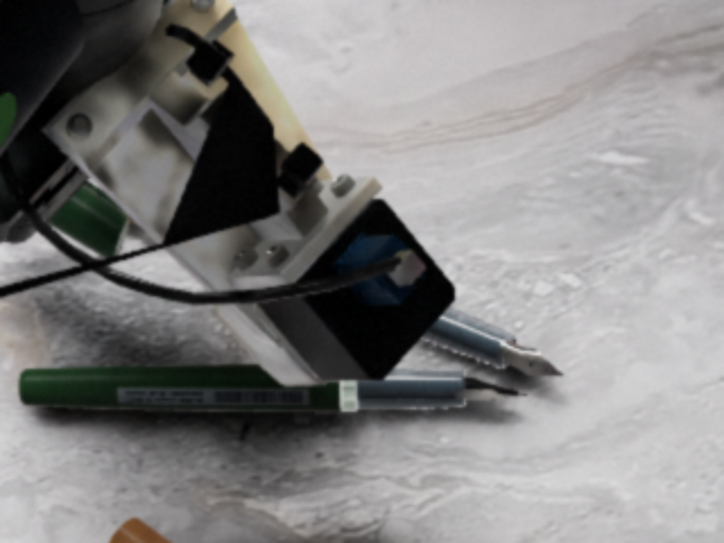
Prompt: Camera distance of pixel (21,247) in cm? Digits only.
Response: 99.6

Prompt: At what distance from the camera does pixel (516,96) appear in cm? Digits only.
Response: 101.2

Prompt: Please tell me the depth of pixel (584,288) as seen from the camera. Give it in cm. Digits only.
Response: 98.0

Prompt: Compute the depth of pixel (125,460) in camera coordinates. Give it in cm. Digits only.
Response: 96.2

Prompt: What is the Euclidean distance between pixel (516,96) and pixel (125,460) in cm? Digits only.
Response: 14.2

